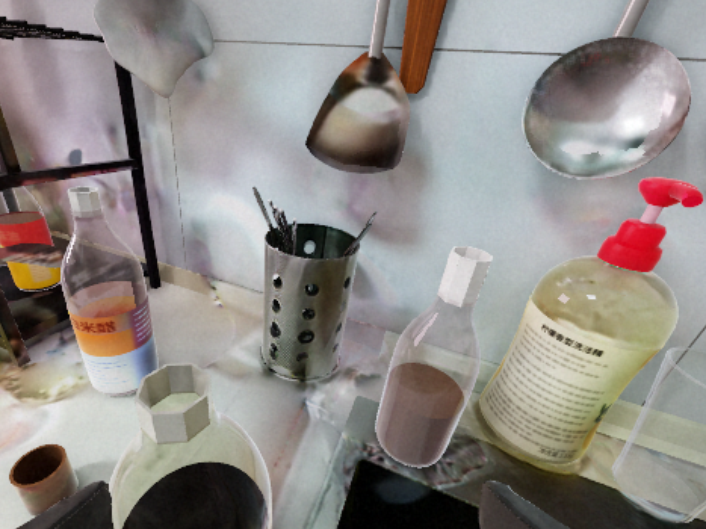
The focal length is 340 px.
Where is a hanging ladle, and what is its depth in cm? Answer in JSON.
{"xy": [617, 83], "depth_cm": 26.6}
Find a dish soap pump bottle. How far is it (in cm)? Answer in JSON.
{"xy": [538, 375], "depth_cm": 30.0}
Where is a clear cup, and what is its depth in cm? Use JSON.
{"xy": [693, 461], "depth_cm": 25.9}
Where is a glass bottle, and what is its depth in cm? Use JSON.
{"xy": [430, 354], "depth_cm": 25.7}
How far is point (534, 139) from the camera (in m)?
0.28
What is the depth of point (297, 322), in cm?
35.3
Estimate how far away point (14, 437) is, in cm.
31.0
